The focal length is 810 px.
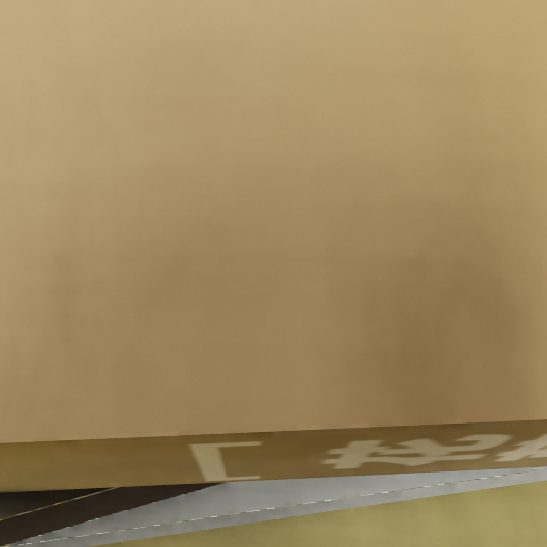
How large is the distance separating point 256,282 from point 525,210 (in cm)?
3.2

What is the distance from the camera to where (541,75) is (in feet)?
0.325

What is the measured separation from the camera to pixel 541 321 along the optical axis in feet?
0.289

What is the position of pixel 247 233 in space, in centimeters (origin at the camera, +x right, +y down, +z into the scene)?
(-0.3, -0.4, 8.9)

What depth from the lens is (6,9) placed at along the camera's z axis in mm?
97

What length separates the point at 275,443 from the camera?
89 millimetres

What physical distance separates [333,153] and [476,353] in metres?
0.028

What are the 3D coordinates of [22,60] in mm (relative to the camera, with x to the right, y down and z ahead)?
(-29, -25, 95)

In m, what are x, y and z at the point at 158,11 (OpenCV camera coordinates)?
(-0.014, -0.031, 0.099)

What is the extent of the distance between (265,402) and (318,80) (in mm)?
39

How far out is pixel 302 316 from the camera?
0.087 m

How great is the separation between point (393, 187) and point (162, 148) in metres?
0.026

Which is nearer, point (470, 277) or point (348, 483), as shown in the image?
point (470, 277)

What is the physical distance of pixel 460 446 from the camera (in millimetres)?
98

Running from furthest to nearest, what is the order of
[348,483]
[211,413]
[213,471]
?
1. [348,483]
2. [213,471]
3. [211,413]

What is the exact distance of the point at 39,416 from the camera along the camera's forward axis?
81 mm

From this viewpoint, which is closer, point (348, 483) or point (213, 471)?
point (213, 471)

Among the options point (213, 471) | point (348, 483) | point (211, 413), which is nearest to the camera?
point (211, 413)

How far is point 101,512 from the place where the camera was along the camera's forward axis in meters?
0.155

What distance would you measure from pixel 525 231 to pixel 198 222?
0.036 meters

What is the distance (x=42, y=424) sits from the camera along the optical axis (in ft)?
0.265

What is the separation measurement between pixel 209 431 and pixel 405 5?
0.187 feet

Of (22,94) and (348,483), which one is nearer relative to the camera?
(22,94)
